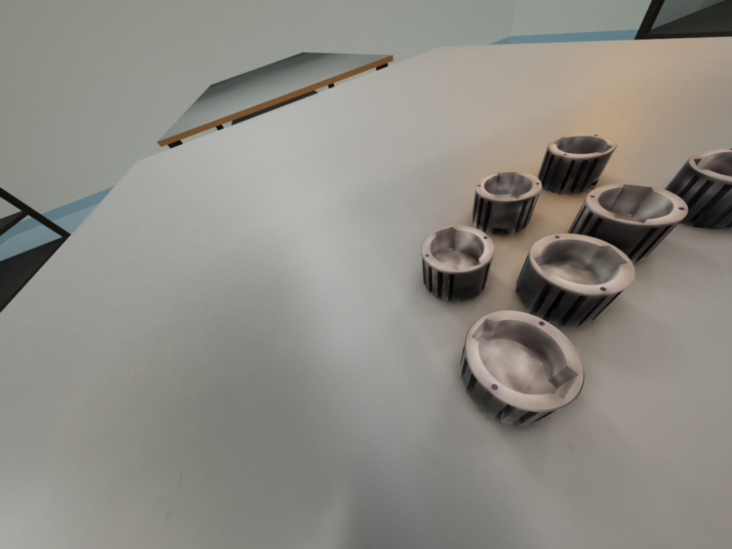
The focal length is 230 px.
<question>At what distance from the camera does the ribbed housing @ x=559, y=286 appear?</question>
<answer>13.4 cm</answer>
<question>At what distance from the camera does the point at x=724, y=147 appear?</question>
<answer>22.8 cm</answer>
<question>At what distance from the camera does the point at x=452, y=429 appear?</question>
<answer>13.3 cm</answer>
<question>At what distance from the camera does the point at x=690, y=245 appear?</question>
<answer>17.1 cm</answer>
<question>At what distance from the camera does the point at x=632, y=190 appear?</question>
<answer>17.4 cm</answer>
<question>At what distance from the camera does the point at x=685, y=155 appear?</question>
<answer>23.2 cm</answer>
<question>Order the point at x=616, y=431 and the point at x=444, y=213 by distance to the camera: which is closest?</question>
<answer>the point at x=616, y=431</answer>
